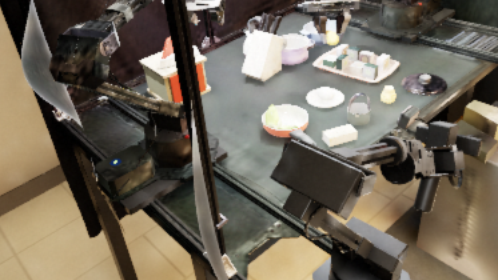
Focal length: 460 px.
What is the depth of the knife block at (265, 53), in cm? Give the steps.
Real size ≈ 14.1 cm
Edges: (258, 79), (272, 33)
Size in the image = √((272 - 258)² + (79 - 33)²) = 48 px
Depth = focal length × real size / size in the image = 460 × 14.1 / 48 = 135.1 cm
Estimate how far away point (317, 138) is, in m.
1.130
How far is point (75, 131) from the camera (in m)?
1.287
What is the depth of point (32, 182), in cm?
224.8
